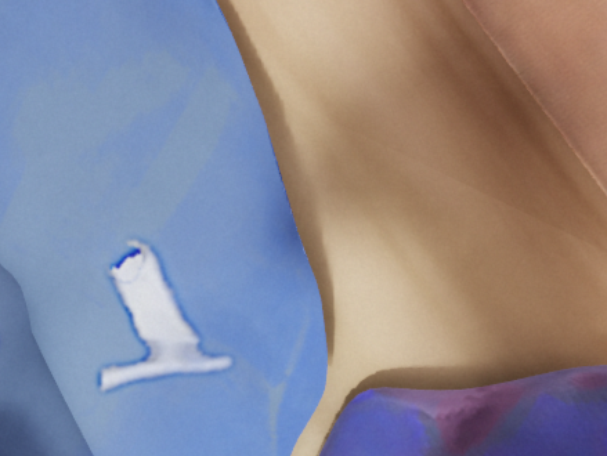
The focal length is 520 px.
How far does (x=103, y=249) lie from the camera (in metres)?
0.223

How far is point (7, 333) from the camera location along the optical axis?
0.669ft

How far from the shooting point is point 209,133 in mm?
239

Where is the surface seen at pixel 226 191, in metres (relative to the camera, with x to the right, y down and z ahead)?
(-0.036, -0.017, 0.236)

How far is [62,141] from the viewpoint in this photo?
0.218 meters

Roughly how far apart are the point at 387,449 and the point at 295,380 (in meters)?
0.051

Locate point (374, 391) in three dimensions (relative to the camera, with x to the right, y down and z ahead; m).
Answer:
(0.034, 0.081, 0.256)

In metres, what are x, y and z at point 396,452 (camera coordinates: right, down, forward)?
(0.041, 0.101, 0.233)

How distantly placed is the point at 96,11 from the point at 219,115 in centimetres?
7.2

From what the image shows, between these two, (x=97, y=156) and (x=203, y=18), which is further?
(x=203, y=18)

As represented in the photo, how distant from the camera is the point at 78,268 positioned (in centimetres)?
22.1

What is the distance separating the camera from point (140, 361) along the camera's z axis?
0.764ft

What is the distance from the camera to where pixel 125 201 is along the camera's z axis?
0.741 ft

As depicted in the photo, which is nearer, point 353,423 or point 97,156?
point 97,156

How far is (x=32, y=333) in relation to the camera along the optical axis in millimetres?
218

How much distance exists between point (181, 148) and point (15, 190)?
7.3 centimetres

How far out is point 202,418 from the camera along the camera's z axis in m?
0.244

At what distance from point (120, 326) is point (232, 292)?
5.4 centimetres

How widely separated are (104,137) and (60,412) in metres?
0.126

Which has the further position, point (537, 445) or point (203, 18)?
point (203, 18)

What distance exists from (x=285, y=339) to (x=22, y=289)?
118 mm
